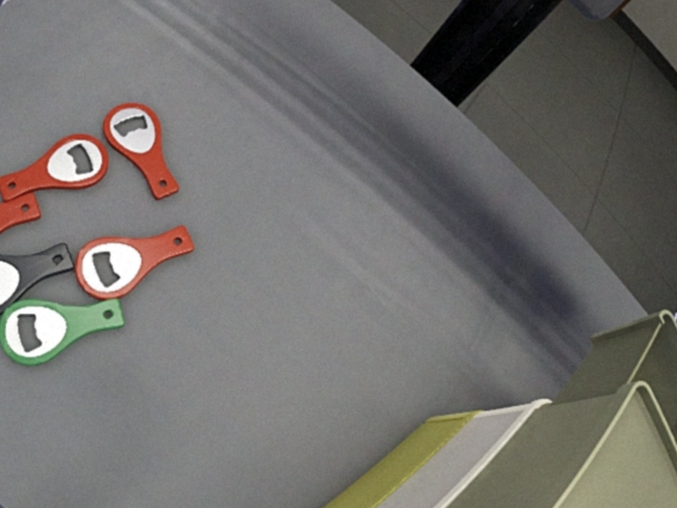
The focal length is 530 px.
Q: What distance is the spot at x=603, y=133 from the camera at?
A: I'd say 79.9 inches.
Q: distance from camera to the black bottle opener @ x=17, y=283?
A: Somewhere near 13.2 inches.
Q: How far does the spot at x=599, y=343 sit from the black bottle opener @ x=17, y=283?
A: 16.6 inches or so.
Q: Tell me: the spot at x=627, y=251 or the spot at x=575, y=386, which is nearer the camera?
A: It looks like the spot at x=575, y=386 is nearer.
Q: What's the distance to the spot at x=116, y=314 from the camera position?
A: Close to 14.1 inches.
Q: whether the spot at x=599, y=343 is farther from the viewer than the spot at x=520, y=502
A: Yes
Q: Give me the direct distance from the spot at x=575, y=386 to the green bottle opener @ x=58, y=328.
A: My estimate is 14.0 inches.
